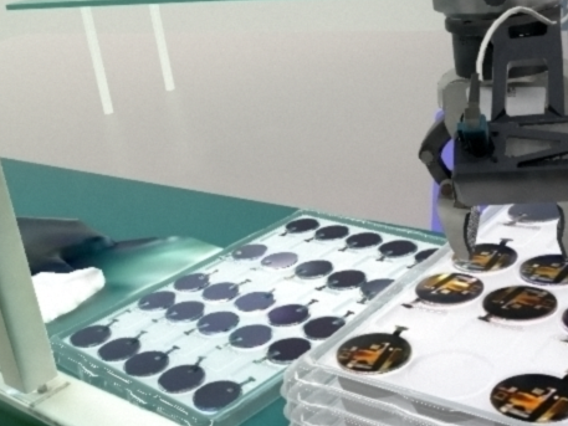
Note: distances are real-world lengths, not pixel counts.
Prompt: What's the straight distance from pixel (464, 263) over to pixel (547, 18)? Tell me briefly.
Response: I get 8.3 inches.

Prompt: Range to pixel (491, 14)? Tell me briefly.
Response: About 18.5 inches from the camera.

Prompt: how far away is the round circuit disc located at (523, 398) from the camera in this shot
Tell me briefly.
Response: Roughly 18.6 inches from the viewpoint.

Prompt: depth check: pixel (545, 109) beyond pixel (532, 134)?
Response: Yep

